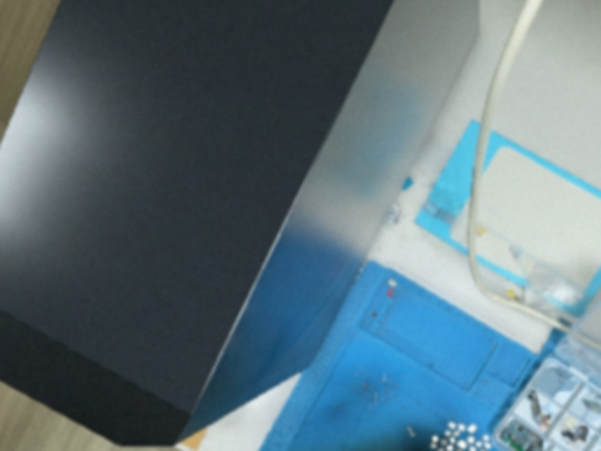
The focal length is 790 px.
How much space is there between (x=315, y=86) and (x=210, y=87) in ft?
0.217

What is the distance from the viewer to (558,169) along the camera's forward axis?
85.4 centimetres

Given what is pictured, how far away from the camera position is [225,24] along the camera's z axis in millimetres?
513

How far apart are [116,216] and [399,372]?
46.1 cm

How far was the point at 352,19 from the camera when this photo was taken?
495 mm

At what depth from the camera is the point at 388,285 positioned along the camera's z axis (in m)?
0.893

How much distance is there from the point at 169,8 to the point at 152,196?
0.115 m

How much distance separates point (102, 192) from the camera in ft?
1.728

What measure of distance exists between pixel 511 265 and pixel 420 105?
22.6 centimetres

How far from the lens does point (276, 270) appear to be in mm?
532

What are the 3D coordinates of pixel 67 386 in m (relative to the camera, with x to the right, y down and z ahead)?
(-0.153, 0.108, 0.527)

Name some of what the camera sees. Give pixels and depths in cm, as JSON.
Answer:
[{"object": "blue edged rectangular sheet", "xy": [547, 211], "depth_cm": 85.4}, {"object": "black computer tower", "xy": [209, 113], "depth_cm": 51.3}, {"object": "white cable", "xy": [515, 35], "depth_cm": 37.9}]

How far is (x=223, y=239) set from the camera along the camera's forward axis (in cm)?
50.7

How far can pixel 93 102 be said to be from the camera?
20.89 inches

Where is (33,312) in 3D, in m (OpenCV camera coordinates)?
(-0.174, 0.059, 0.534)
